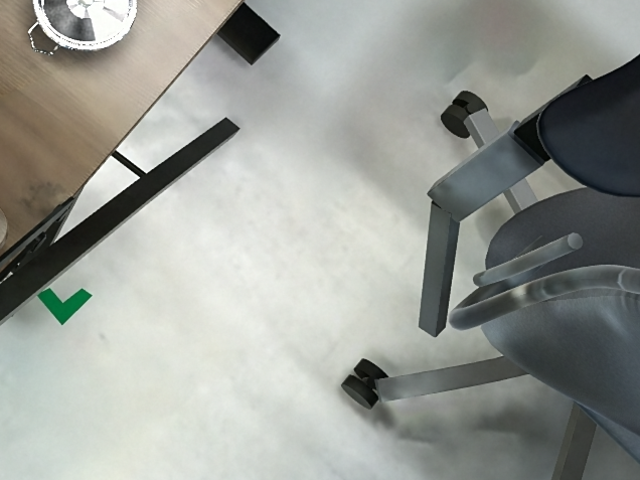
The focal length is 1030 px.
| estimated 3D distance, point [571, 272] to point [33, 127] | 52.2 centimeters |
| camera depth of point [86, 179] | 98.7 centimeters |
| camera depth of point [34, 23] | 100.4 centimeters |
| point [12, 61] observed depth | 99.2 centimeters |
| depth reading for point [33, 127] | 98.5 centimeters |
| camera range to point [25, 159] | 97.8 centimeters |
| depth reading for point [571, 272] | 94.8 centimeters |
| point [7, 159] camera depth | 97.4 centimeters |
